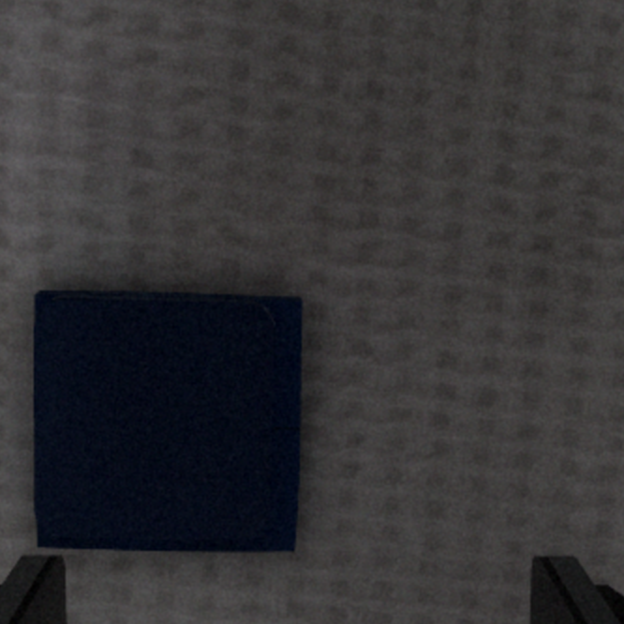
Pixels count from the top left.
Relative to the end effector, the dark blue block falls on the left.
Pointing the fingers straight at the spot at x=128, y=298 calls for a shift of 4.1 cm left and 4.7 cm up.
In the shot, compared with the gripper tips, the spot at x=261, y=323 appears higher.
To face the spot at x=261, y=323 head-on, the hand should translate 0.9 cm left and 4.1 cm up.
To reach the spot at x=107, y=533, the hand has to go left.
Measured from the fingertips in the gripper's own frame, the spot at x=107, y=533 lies 4.7 cm left, 1.2 cm down and 4.6 cm forward.
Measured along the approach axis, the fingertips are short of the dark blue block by 4.6 cm.
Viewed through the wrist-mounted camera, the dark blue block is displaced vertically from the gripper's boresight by 1.5 cm up.
